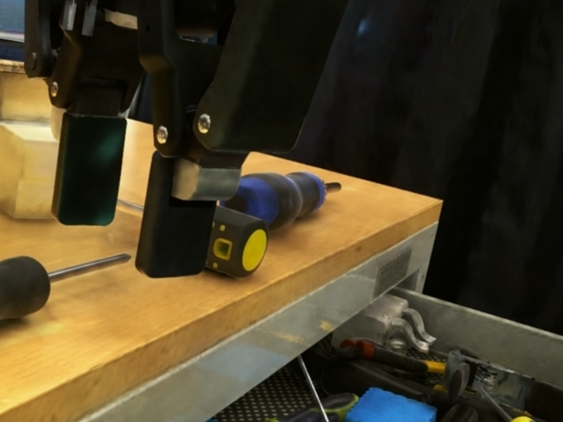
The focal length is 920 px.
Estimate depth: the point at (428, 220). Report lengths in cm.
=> 78.3cm
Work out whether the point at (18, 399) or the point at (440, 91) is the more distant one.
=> the point at (440, 91)
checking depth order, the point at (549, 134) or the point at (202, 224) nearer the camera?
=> the point at (202, 224)
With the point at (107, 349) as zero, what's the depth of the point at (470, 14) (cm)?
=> 102.1cm
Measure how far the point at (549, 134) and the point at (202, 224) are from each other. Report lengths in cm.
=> 124.1cm
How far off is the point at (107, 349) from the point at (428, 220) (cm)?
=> 47.6cm
